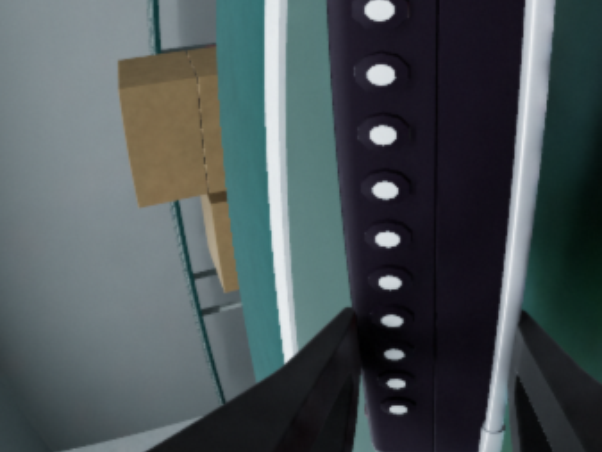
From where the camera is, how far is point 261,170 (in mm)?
588

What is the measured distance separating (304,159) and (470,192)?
1.194 ft

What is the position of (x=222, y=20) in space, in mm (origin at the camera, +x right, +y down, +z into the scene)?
(-118, -273, 670)

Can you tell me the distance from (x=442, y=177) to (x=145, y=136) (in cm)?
193.7

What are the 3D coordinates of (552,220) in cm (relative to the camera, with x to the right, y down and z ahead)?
(9.1, -0.1, 17.4)

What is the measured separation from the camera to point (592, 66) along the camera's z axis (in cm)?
13.8

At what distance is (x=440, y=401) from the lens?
117mm

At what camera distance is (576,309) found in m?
0.172

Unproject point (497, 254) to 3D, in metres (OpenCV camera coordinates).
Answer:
(0.036, 0.006, 0.091)

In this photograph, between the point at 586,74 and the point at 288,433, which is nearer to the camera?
the point at 288,433

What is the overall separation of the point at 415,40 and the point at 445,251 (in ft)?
0.130

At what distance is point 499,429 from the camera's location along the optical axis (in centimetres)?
11.6

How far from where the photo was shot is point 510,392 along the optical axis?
10.2 centimetres

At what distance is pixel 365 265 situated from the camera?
0.324 feet

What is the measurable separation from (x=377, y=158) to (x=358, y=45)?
0.019m

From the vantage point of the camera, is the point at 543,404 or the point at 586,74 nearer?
the point at 543,404

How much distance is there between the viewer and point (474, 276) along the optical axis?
9.5cm

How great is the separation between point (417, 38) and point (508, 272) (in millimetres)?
46

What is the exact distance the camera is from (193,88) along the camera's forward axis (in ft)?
6.080

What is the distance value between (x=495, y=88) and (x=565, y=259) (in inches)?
4.84
